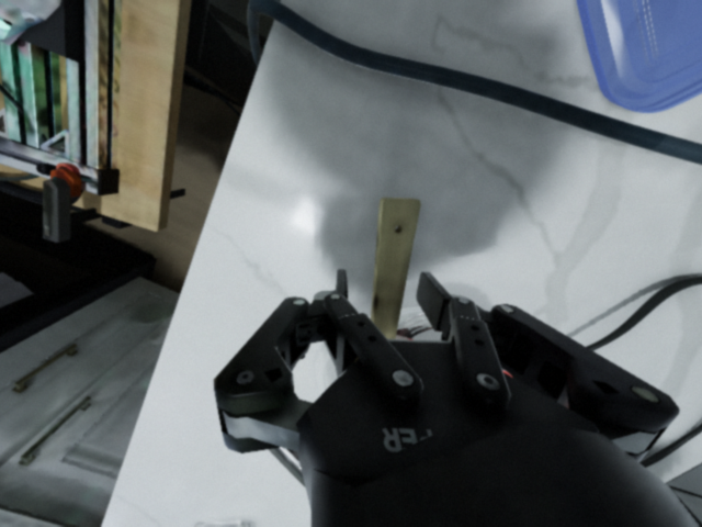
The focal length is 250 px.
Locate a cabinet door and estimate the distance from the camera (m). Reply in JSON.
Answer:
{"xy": [9, 389], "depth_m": 0.527}

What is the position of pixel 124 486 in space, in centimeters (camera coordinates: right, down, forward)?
(-33.9, 32.8, 32.9)

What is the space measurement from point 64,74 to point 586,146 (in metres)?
0.594

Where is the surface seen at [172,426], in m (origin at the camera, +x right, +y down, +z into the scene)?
(-0.230, 0.205, 0.287)

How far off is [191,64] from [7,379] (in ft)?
2.910

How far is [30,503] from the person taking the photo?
424 mm

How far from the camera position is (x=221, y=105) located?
0.923 m

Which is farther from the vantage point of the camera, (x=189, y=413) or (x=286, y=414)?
(x=189, y=413)

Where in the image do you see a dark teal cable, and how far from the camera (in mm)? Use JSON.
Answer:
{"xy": [508, 97], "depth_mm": 146}

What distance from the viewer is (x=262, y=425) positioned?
0.070 m

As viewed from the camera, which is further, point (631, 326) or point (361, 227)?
point (631, 326)

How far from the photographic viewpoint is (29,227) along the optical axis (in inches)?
33.14

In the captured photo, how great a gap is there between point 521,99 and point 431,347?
14.5 cm

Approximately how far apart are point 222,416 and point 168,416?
0.311 metres

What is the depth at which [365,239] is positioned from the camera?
21.5cm

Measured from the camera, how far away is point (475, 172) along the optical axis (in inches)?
7.91

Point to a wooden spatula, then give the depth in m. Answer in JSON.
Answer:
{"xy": [399, 243], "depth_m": 0.163}

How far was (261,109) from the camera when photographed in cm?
17.3

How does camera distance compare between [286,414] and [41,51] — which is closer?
[286,414]

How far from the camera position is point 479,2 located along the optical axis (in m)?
0.163
